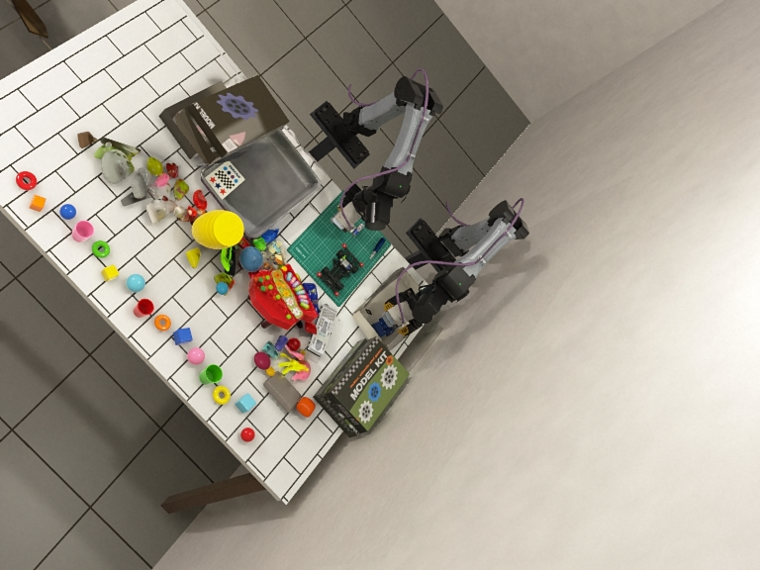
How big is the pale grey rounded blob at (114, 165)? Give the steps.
True span ≈ 7.7 cm
Edges: (106, 152), (123, 178)
Span in the image = √((123 − 106)² + (178 − 152)²) = 31 px
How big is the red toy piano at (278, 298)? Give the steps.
True span ≈ 16.7 cm
Edges: (265, 270), (292, 326)
Span in the image = √((292 − 265)² + (326 − 270)²) = 62 px
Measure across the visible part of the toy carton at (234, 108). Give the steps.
True span ≈ 15.3 cm
Edges: (224, 89), (252, 142)
Span in the image = √((252 − 224)² + (142 − 89)²) = 60 px
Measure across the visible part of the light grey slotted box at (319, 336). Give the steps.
True span ≈ 14.2 cm
Edges: (314, 354), (330, 307)
Span in the image = √((330 − 314)² + (354 − 307)²) = 50 px
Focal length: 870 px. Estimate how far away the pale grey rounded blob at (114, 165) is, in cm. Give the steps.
Distance = focal length × true span ÷ span in the image = 870 × 7.7 ÷ 31 = 216.1 cm
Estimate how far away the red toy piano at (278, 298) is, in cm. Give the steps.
Distance = focal length × true span ÷ span in the image = 870 × 16.7 ÷ 62 = 234.3 cm
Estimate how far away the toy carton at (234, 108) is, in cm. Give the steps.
Distance = focal length × true span ÷ span in the image = 870 × 15.3 ÷ 60 = 221.8 cm
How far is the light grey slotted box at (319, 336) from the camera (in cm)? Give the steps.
Distance = focal length × true span ÷ span in the image = 870 × 14.2 ÷ 50 = 247.1 cm
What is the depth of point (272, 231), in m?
2.37
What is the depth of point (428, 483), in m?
1.78
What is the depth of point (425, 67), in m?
4.10
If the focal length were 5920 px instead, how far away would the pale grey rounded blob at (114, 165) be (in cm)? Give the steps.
Distance = focal length × true span ÷ span in the image = 5920 × 7.7 ÷ 31 = 1470.5 cm
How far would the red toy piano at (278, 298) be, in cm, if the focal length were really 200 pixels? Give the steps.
Distance = focal length × true span ÷ span in the image = 200 × 16.7 ÷ 62 = 53.9 cm
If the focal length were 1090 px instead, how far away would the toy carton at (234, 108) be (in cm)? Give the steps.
Distance = focal length × true span ÷ span in the image = 1090 × 15.3 ÷ 60 = 277.9 cm
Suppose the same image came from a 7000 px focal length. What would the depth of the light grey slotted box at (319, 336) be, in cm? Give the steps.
Distance = focal length × true span ÷ span in the image = 7000 × 14.2 ÷ 50 = 1988.0 cm
